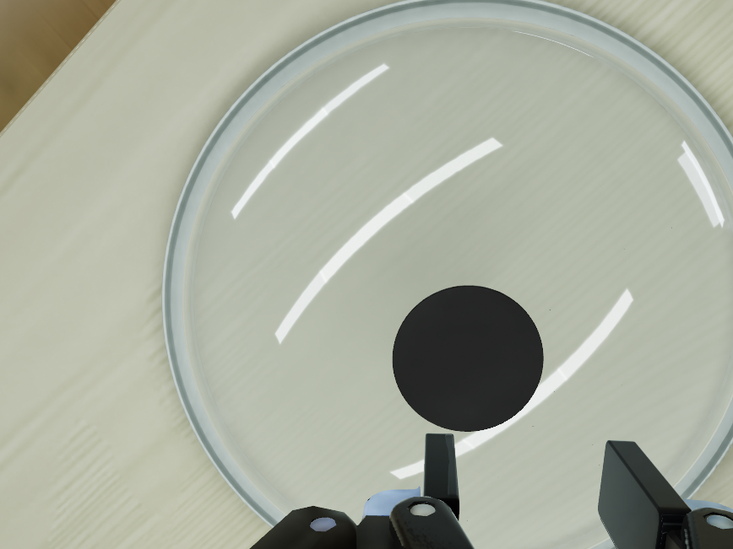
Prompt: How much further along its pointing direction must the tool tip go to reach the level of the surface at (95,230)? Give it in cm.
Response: 15.8 centimeters

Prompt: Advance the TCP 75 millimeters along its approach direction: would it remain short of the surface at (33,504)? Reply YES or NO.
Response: YES

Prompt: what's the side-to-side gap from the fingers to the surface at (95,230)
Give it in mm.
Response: left by 180 millimeters

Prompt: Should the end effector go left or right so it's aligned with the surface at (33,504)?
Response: left

